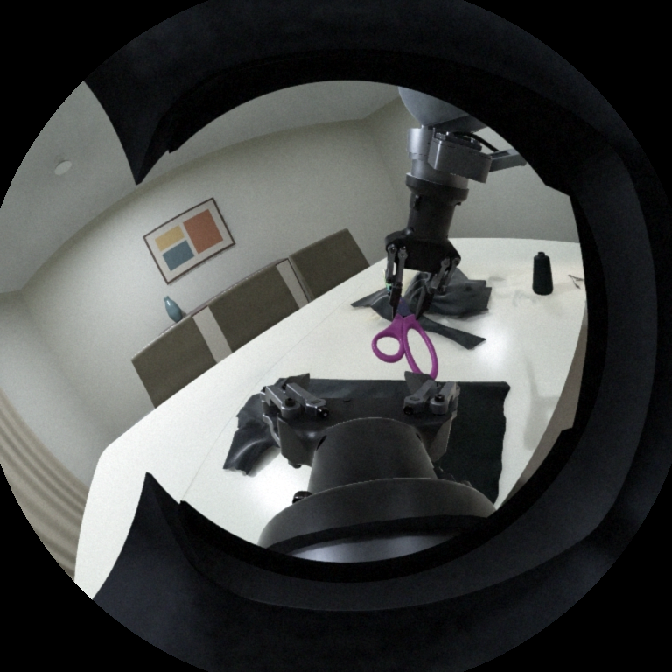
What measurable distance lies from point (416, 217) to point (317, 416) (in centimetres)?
21.9

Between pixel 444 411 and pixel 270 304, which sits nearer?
pixel 444 411

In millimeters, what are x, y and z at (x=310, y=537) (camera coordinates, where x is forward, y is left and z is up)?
(35, 5, -37)

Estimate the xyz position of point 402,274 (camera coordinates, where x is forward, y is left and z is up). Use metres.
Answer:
(0.278, -0.078, 0.072)

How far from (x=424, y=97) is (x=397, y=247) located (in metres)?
0.165

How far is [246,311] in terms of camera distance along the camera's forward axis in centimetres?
132.7

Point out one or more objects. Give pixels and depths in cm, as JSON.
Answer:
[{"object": "black thread cone", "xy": [543, 276], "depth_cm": 48.9}, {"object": "purple handled scissors", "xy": [402, 331], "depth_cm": 32.8}, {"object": "dark fabric strip", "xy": [467, 341], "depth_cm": 51.5}]

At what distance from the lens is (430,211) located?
215 millimetres

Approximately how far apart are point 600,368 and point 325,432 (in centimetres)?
10.0

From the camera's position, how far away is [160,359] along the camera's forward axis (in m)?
1.132

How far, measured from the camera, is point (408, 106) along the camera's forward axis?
15.5 centimetres

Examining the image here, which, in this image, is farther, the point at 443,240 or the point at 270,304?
the point at 270,304

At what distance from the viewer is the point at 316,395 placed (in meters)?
0.574

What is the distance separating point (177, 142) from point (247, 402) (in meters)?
0.727

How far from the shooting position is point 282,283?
1403 millimetres

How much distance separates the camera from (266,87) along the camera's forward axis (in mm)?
9

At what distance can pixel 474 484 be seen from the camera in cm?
26.2

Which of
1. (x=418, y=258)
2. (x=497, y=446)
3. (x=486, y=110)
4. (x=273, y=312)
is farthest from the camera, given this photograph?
(x=273, y=312)
